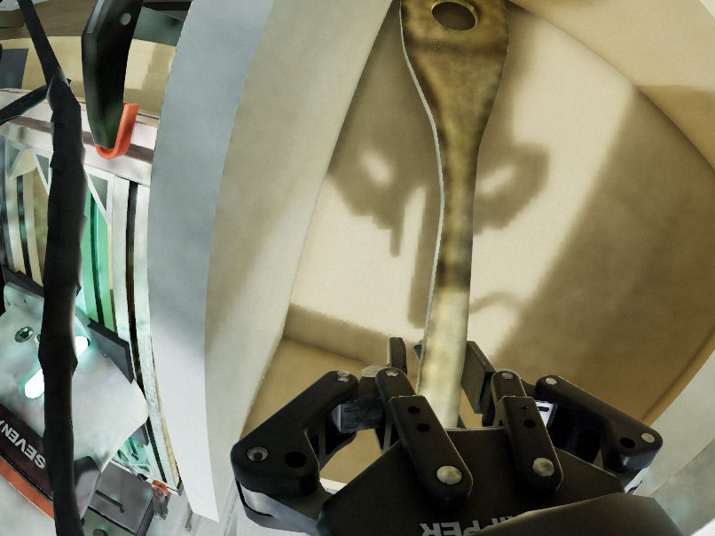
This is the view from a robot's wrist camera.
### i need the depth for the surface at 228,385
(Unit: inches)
4.6 inches.

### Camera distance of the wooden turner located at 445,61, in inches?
5.3 inches.

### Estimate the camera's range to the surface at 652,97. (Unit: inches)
5.6 inches.

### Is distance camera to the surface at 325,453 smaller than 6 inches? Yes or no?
Yes.

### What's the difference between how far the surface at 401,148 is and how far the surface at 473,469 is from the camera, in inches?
4.9 inches.

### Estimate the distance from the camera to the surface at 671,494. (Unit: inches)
2.6 inches.

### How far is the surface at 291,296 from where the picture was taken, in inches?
9.7 inches.

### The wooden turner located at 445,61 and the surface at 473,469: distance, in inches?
6.6 inches.

